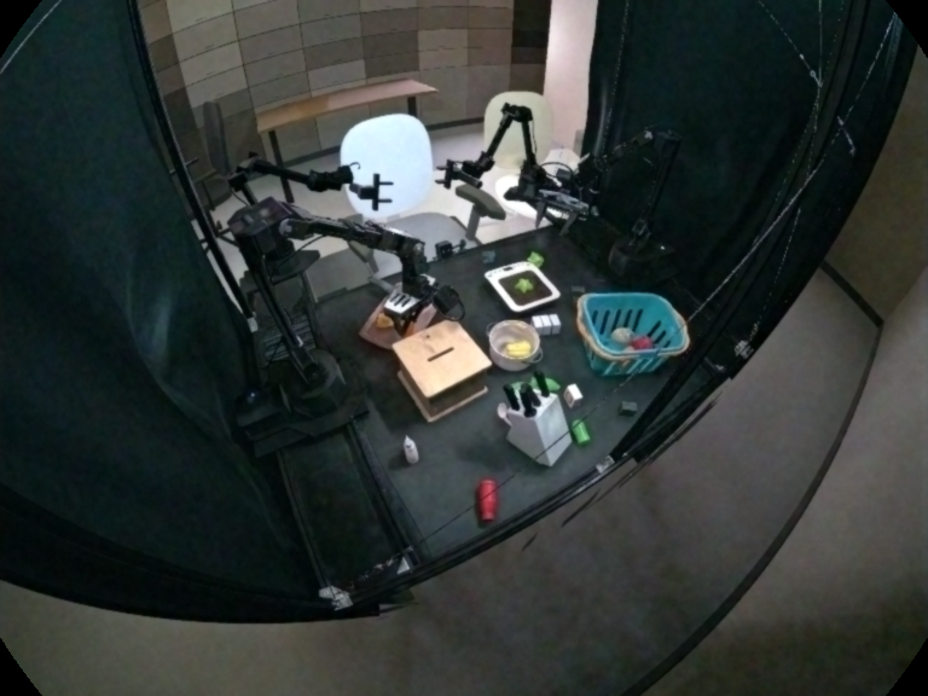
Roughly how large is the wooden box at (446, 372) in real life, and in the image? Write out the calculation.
Real span ≈ 18.4 cm
Endpoints: (422, 330), (465, 405)
Apparent span = √((465 - 422)² + (405 - 330)²) = 86 px
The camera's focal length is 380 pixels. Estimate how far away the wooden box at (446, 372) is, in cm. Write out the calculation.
Depth = focal length × real span / apparent span = 380 × 18.4 / 86 = 81.3 cm
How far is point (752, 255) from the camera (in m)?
0.295
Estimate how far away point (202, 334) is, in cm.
61.8
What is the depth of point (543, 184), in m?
1.283
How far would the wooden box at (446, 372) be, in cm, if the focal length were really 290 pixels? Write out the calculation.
Depth = focal length × real span / apparent span = 290 × 18.4 / 86 = 62.0 cm
